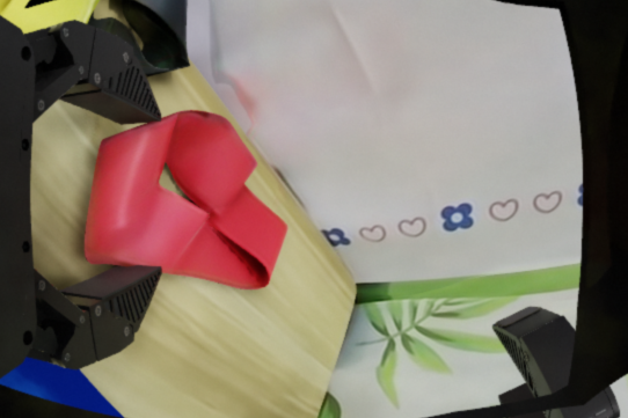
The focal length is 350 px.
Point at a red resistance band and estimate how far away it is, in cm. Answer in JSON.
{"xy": [236, 253], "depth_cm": 26.4}
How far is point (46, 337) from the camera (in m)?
0.088
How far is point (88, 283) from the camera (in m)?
0.142
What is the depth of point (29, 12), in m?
0.135
